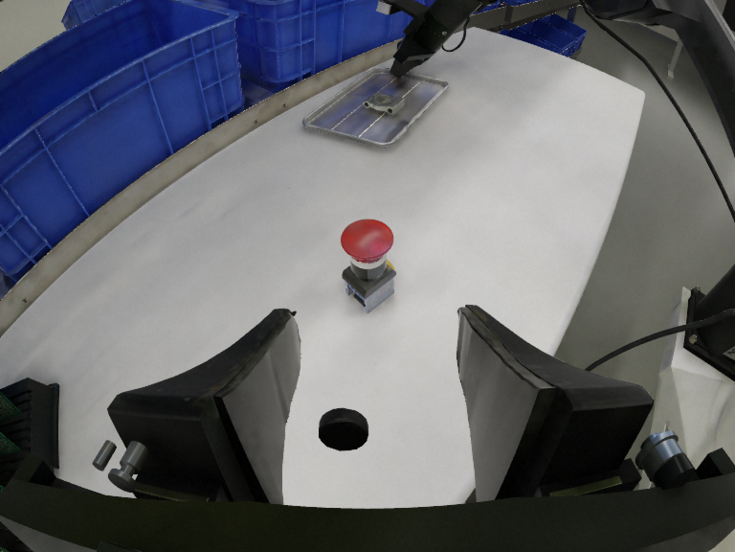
How much depth separates the spot at (579, 222) from the silver metal tray at (340, 109)? Measure in centimetres. Tell me briefly.
=> Close to 14.8 centimetres.
depth from camera for the spot at (337, 35)
Measure in centimetres. Answer in a sentence.
=> I'd estimate 53.1 centimetres.
Can you tell how far the spot at (72, 421) is from the camera? Measure in centimetres. Tell me briefly.
=> Roughly 25.7 centimetres from the viewpoint.
Which is farther from the spot the photo was taken from, the spot at (687, 274) or the grey metal clamp block at (386, 103)? Answer in a sentence.
=> The spot at (687, 274) is deeper.
I need the actual distance from the grey metal clamp block at (386, 103) to the silver metal tray at (340, 109), not the on-screen one. Measure in centimetres. Tell me briefly.
=> Just about 7.1 centimetres.
does the spot at (732, 104) exceed 10 centimetres in distance from the camera
Yes or no?
=> yes
Compared with the spot at (610, 380), is the spot at (692, 245) closer to the camera? Yes or no?
=> no
How far apart, point to point, are the spot at (72, 421) and the spot at (610, 380)? Measure in centimetres. Tell me briefly.
=> Just about 39.8 centimetres.
